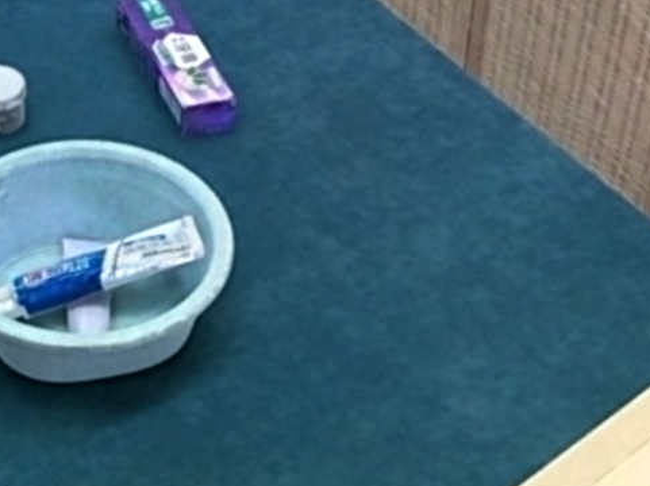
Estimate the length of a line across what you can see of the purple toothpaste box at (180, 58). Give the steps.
True span ≈ 6.6 cm
Edges: (148, 78), (203, 45)
Span in pixels = √((203 - 148)² + (78 - 45)²) = 64 px
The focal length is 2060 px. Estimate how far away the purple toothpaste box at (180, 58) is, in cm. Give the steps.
Distance = focal length · true span / span in pixels = 2060 · 6.6 / 64 = 212.4 cm
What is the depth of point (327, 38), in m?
2.182
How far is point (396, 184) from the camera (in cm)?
204.5
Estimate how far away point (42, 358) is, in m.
1.771
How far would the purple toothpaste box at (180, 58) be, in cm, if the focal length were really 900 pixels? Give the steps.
Distance = focal length · true span / span in pixels = 900 · 6.6 / 64 = 92.8 cm
